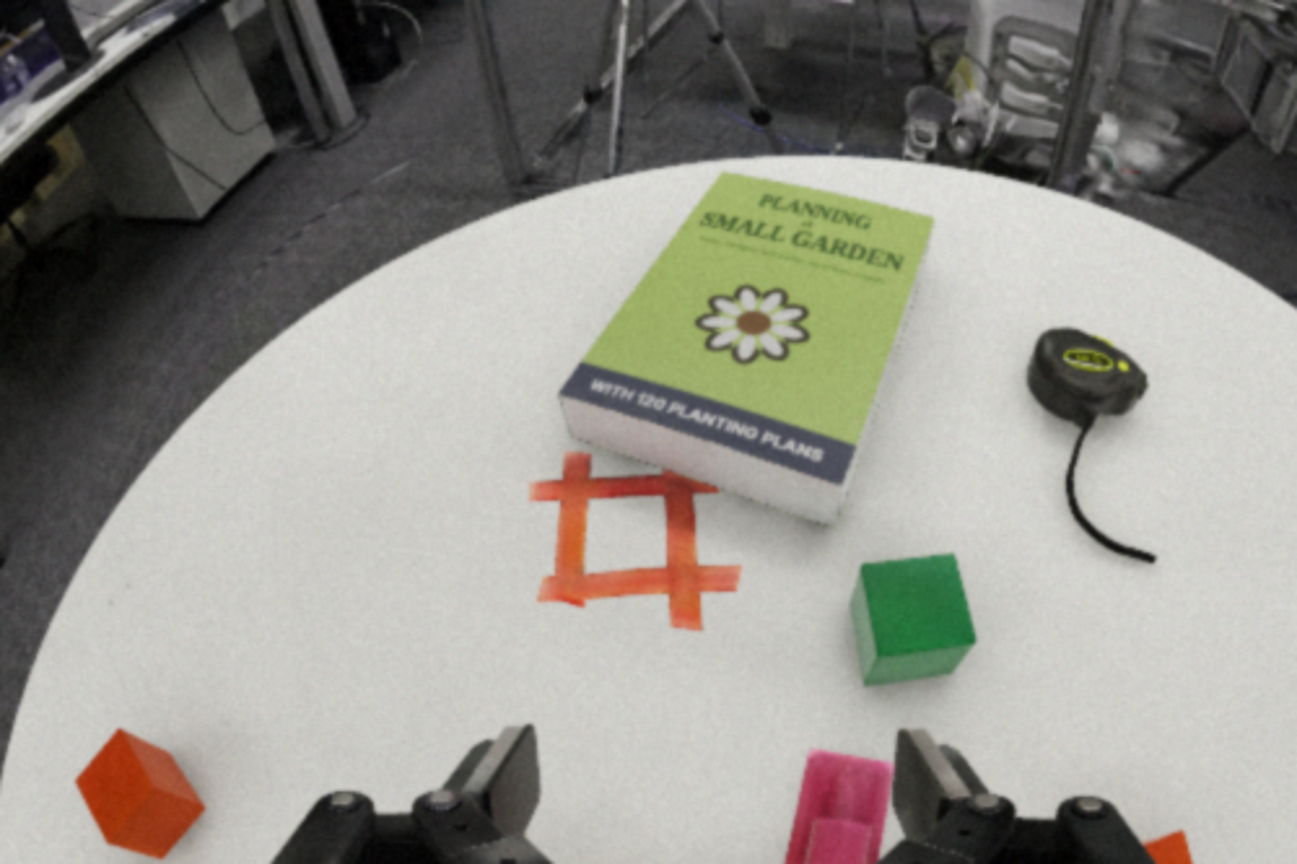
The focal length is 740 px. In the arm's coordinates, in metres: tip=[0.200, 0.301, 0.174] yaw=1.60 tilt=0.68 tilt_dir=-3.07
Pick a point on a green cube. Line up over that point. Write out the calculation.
Green cube: pixel (909, 626)
Spot straight below the gripper: (731, 826)
Error right in the image ≈ 0.086 m
Error up in the image ≈ 0.085 m
Image right, in the arm's axes = (cos(yaw), sin(yaw)) = (cos(1.60), sin(1.60)) = (-0.029, 1.000)
Image up, in the arm's axes = (-sin(yaw), cos(yaw)) = (-1.000, -0.029)
Move = error right × image right + error up × image up = 0.086 × (-0.029, 1.000) + 0.085 × (-1.000, -0.029) = (-0.087, 0.084) m
Goal = tip + move = (0.200, 0.301) + (-0.087, 0.084) = (0.113, 0.385) m
Length of the move = √((-0.087)² + 0.084²) = 0.121 m
Lined up before moving (within 0.02 m)? 0.121 ≥ 0.02, so no
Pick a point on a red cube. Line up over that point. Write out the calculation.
Red cube: pixel (167, 805)
Spot straight below the gripper: (731, 826)
Error right in the image ≈ -0.304 m
Error up in the image ≈ -0.034 m (measured in the arm's xy plane; from this camera angle, the point appears above the landing spot)
Image right, in the arm's axes = (cos(yaw), sin(yaw)) = (cos(1.60), sin(1.60)) = (-0.029, 1.000)
Image up, in the arm's axes = (-sin(yaw), cos(yaw)) = (-1.000, -0.029)
Move = error right × image right + error up × image up = -0.304 × (-0.029, 1.000) + (-0.034) × (-1.000, -0.029) = (0.043, -0.303) m
Goal = tip + move = (0.200, 0.301) + (0.043, -0.303) = (0.243, -0.002) m
Length of the move = √(0.043² + (-0.303)²) = 0.306 m
Lined up before moving (within 0.02 m)? 0.306 ≥ 0.02, so no
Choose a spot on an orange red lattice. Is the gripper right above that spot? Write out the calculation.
Orange red lattice: pixel (680, 582)
Spot straight below the gripper: (731, 826)
Error right in the image ≈ -0.027 m
Error up in the image ≈ 0.136 m
Image right, in the arm's axes = (cos(yaw), sin(yaw)) = (cos(1.60), sin(1.60)) = (-0.029, 1.000)
Image up, in the arm's axes = (-sin(yaw), cos(yaw)) = (-1.000, -0.029)
Move = error right × image right + error up × image up = -0.027 × (-0.029, 1.000) + 0.136 × (-1.000, -0.029) = (-0.135, -0.031) m
Goal = tip + move = (0.200, 0.301) + (-0.135, -0.031) = (0.065, 0.270) m
Length of the move = √((-0.135)² + (-0.031)²) = 0.139 m
Lined up (within 0.02 m)? 0.139 ≥ 0.02, so no
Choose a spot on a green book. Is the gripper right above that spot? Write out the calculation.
Green book: pixel (766, 398)
Spot straight below the gripper: (731, 826)
Error right in the image ≈ 0.023 m
Error up in the image ≈ 0.229 m
Image right, in the arm's axes = (cos(yaw), sin(yaw)) = (cos(1.60), sin(1.60)) = (-0.029, 1.000)
Image up, in the arm's axes = (-sin(yaw), cos(yaw)) = (-1.000, -0.029)
Move = error right × image right + error up × image up = 0.023 × (-0.029, 1.000) + 0.229 × (-1.000, -0.029) = (-0.230, 0.016) m
Goal = tip + move = (0.200, 0.301) + (-0.230, 0.016) = (-0.030, 0.317) m
Length of the move = √((-0.230)² + 0.016²) = 0.231 m
Lined up (within 0.02 m)? 0.231 ≥ 0.02, so no
